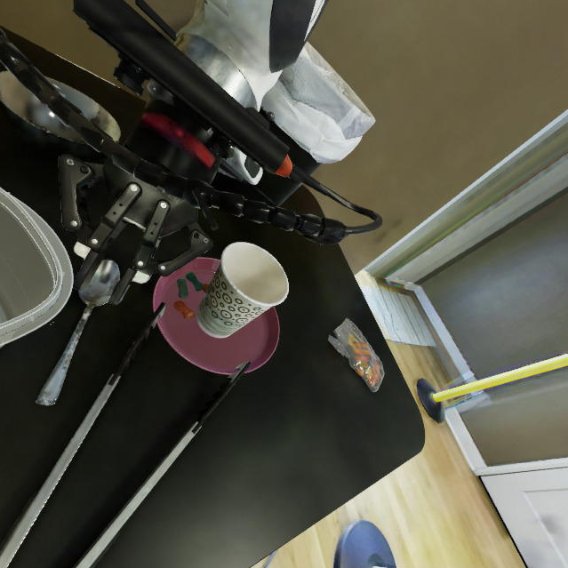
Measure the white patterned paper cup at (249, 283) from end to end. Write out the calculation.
True size ≈ 12.6 cm
Opposite edges: (227, 336), (264, 250)
Apparent size = √((264 - 227)² + (336 - 250)²) = 94 px
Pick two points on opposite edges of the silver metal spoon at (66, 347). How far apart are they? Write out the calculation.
True size ≈ 16.1 cm
Opposite edges: (37, 404), (112, 259)
Apparent size = √((112 - 37)² + (404 - 259)²) = 163 px
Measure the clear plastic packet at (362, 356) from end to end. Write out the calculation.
True size ≈ 13.0 cm
Opposite edges: (337, 328), (382, 379)
Apparent size = √((382 - 337)² + (379 - 328)²) = 68 px
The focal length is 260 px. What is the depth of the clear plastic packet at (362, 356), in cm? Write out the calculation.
Depth = focal length × true size / apparent size = 260 × 13.0 / 68 = 49.7 cm
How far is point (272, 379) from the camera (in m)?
0.383
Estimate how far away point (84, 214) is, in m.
0.239
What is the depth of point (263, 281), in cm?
35.3
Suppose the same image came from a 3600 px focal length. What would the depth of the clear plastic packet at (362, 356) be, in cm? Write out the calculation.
Depth = focal length × true size / apparent size = 3600 × 13.0 / 68 = 688.2 cm
